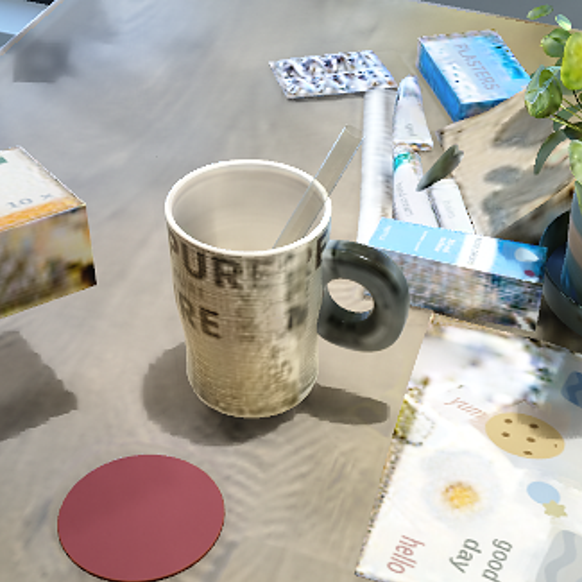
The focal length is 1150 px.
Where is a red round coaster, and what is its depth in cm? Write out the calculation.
Pixel: (108, 529)
Endpoints: (57, 519), (223, 519)
Apparent span = 223 − 57 = 166 px
Actual span ≈ 8.8 cm
Distance from the camera = focal length × actual span / apparent span = 1150 × 8.8 / 166 = 61.0 cm
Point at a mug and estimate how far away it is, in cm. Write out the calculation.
Pixel: (242, 353)
Endpoints: (270, 161), (307, 392)
Apparent span = √((307 − 270)² + (392 − 161)²) = 234 px
Actual span ≈ 13.9 cm
Distance from the camera = focal length × actual span / apparent span = 1150 × 13.9 / 234 = 68.3 cm
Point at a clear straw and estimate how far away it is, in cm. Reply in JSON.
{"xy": [294, 228], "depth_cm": 64.0}
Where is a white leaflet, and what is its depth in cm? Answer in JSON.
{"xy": [495, 457], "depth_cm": 67.7}
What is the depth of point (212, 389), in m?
0.675
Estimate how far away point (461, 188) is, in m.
0.879
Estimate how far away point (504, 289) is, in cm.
74.7
